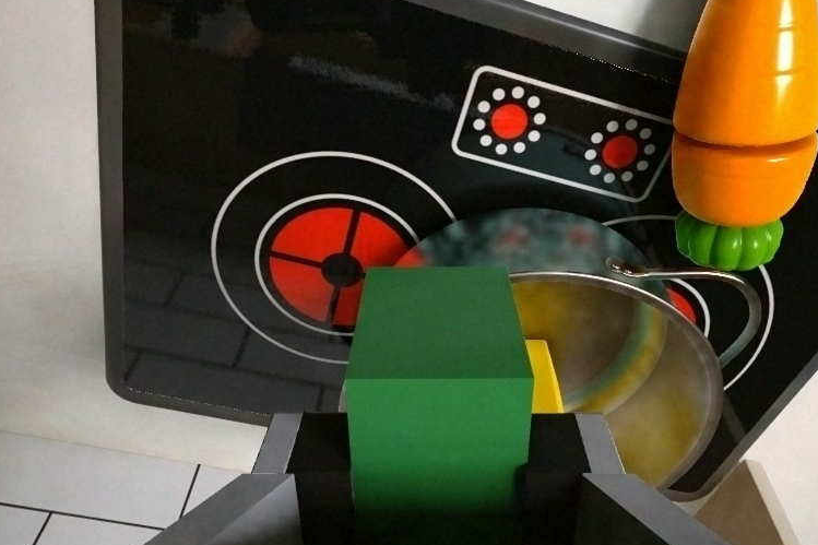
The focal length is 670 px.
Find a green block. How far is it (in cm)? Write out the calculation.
Pixel: (458, 469)
Edge pixels: (347, 417), (530, 417)
Span in the image = 530 - 347 = 183 px
Physical span ~ 2.6 cm
Distance from the camera = focal length * physical span / span in the image = 670 * 2.6 / 183 = 9.5 cm
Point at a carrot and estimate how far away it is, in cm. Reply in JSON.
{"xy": [749, 35], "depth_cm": 16.1}
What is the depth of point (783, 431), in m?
0.297
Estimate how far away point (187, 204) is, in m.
0.221
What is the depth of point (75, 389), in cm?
27.8
